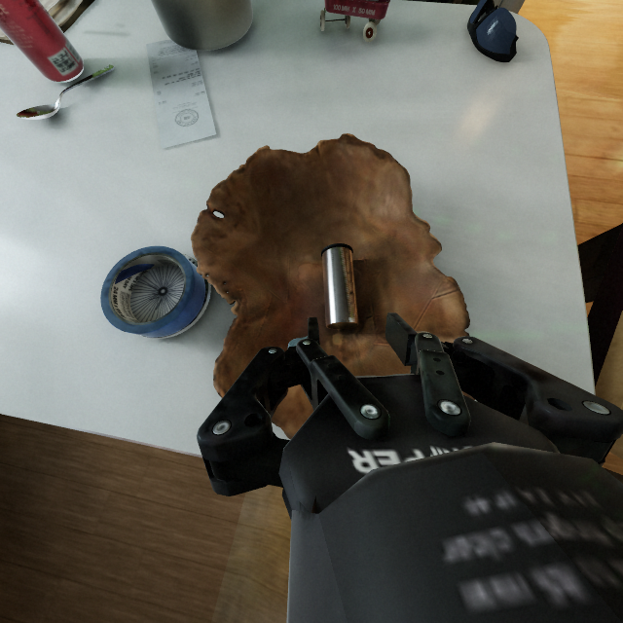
the camera and the white paper located at column 187, row 122 more than 20 cm apart?
=> yes
I'd like the distance from the camera to the red can located at column 19, row 29.
=> 29.9 cm
Would point column 28, row 548 be more than 40 cm from the camera in this shot?
=> yes
Which of the red toy located at column 334, row 7 and the metal cylinder located at column 344, row 316 is at the greater distance from the camera?
=> the red toy
